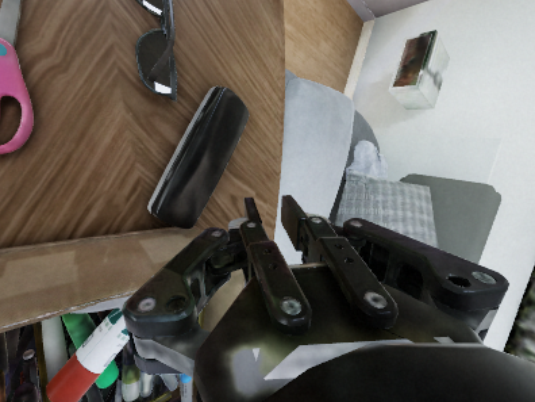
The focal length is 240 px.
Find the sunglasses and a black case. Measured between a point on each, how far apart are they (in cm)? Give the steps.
Sunglasses: pixel (157, 65), depth ≈ 20.3 cm
Black case: pixel (183, 172), depth ≈ 24.3 cm
Gap in the image plane ≈ 8.8 cm
Depth gap = 24.3 - 20.3 = 4.0 cm
Straight-line distance = sqrt(gap in the image plane^2 + depth gap^2) = sqrt(8.8^2 + 4.0^2) = 9.7 cm
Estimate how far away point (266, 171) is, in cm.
35.2
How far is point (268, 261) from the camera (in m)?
0.091
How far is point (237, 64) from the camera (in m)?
0.291
